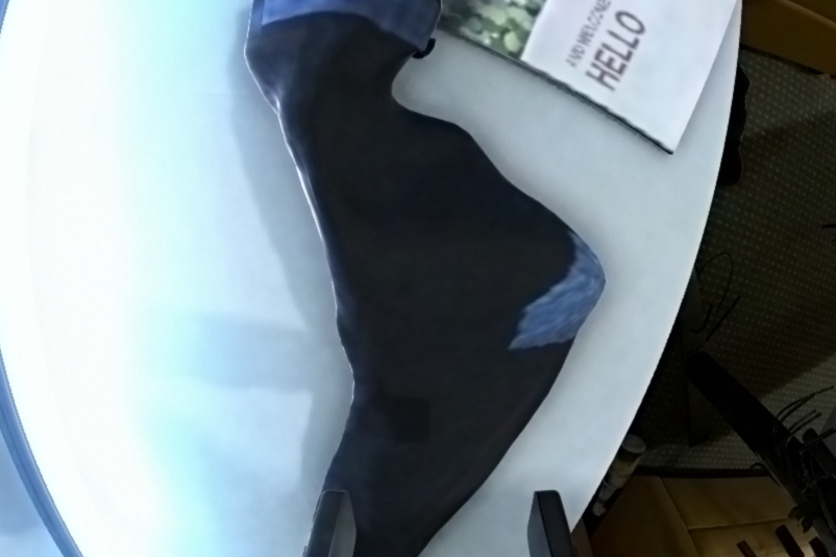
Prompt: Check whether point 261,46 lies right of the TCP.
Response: No.

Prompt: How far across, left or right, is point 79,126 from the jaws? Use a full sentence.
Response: The left/right gap between the gripper fingers and point 79,126 measures 0.185 metres to the left.

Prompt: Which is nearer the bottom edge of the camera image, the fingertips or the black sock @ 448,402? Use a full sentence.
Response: The fingertips are nearer the bottom of the camera image than the black sock @ 448,402.

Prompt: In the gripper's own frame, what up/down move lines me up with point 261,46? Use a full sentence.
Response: The gripper's vertical error to point 261,46, expressed in its own frame, is 0.135 metres up.

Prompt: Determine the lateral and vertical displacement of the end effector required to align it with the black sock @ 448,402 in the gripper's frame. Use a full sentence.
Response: Aligning the claw with the black sock @ 448,402 in the tool frame takes 0.003 metres to the right and 0.013 metres up.

